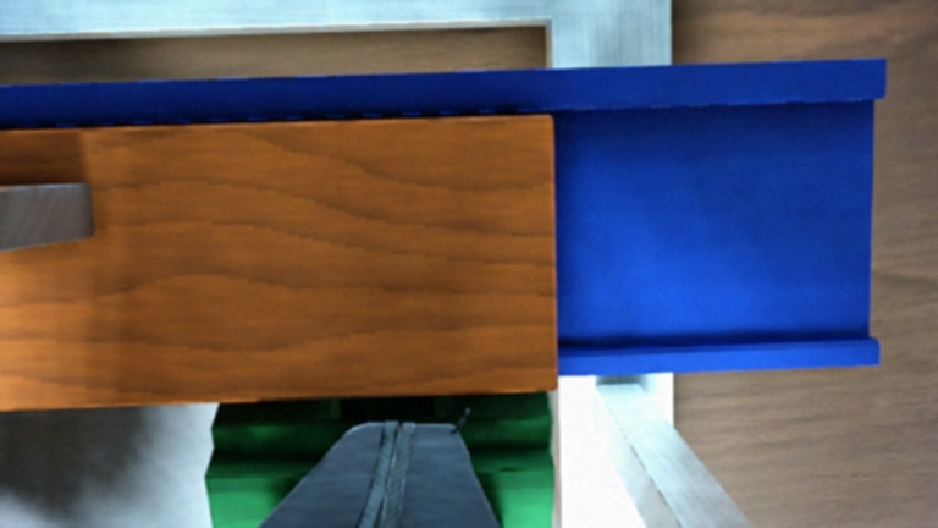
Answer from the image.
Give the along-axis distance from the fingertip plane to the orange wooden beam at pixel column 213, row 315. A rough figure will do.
1 cm
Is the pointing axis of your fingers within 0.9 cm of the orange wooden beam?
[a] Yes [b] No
[b] No
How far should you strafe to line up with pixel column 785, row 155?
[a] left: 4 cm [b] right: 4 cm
[b] right: 4 cm
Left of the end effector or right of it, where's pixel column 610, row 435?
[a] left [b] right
[b] right
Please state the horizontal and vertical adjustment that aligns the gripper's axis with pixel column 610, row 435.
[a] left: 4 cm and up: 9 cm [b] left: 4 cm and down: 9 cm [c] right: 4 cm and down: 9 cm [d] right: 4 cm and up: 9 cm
[c] right: 4 cm and down: 9 cm
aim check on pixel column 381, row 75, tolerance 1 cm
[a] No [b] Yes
[a] No
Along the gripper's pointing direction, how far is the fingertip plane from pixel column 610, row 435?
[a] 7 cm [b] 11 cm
[b] 11 cm
